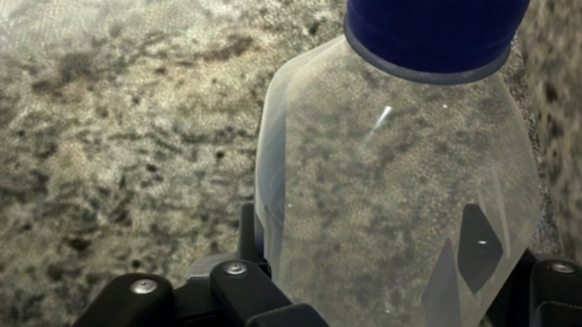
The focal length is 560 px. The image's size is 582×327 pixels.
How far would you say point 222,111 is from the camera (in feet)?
0.959

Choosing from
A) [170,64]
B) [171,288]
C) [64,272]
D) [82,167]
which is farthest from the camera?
[170,64]

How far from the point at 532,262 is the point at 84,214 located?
0.205 meters

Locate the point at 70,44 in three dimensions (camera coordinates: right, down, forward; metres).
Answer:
(-0.119, -0.064, 0.301)

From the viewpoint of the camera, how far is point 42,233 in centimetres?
26.1

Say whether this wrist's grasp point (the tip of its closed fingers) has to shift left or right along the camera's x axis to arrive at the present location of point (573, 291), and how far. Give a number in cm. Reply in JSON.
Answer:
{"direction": "right", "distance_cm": 3.7}

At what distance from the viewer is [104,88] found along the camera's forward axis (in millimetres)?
293

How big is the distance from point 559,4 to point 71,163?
10.10 inches

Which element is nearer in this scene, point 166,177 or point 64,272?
point 64,272

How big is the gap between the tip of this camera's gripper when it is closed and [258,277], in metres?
0.063

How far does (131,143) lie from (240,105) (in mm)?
59

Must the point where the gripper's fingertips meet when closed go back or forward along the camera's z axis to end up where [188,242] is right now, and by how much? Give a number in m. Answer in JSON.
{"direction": "forward", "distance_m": 0.093}

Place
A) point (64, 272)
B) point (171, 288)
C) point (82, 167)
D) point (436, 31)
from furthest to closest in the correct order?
1. point (82, 167)
2. point (64, 272)
3. point (171, 288)
4. point (436, 31)

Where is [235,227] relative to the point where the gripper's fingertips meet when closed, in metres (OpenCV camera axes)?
(-0.048, 0.011, 0.097)

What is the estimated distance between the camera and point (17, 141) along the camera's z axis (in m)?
0.278

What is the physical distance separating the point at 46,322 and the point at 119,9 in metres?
0.171

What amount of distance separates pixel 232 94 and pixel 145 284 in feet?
0.642

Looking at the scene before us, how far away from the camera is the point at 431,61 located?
0.093m

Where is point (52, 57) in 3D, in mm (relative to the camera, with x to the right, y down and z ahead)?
(-127, -57, 298)

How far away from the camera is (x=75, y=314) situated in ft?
0.812

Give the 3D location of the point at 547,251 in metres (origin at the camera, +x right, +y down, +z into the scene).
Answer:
(0.127, 0.043, 0.275)

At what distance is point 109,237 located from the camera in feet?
0.860

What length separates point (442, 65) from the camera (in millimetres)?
93

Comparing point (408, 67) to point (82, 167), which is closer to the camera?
point (408, 67)

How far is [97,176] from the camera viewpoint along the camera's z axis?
273mm

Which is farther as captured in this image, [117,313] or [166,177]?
[166,177]

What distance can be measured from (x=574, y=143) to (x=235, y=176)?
16.5 centimetres
